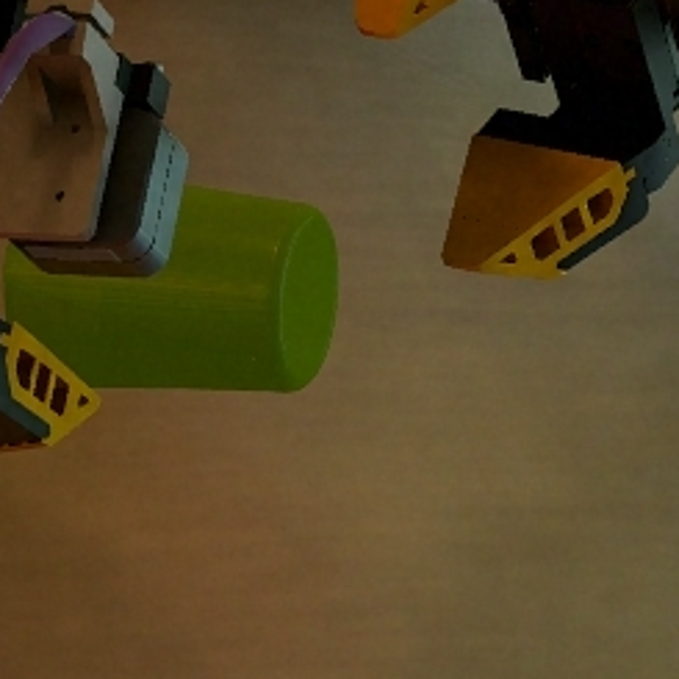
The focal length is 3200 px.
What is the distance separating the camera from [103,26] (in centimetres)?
86.1

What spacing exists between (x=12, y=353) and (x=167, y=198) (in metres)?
0.074

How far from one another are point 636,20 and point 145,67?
20.4 centimetres

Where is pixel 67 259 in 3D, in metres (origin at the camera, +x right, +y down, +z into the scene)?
(-0.074, -0.022, 0.876)

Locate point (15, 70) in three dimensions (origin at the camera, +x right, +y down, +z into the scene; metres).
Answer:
(-0.083, -0.069, 0.822)

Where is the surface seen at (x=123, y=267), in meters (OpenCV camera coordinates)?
(-0.059, -0.020, 0.875)

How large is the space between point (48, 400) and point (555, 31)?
0.734 ft

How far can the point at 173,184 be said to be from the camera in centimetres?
88.1

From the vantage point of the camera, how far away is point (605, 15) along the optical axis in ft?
3.351

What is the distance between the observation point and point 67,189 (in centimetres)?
86.3

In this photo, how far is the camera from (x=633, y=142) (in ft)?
3.436

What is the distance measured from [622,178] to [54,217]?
0.246m

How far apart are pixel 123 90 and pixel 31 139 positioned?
0.028 m

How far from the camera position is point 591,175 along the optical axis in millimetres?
1035

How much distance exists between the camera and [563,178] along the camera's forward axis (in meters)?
1.038

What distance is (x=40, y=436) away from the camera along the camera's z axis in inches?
36.76

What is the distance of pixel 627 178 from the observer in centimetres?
104.1
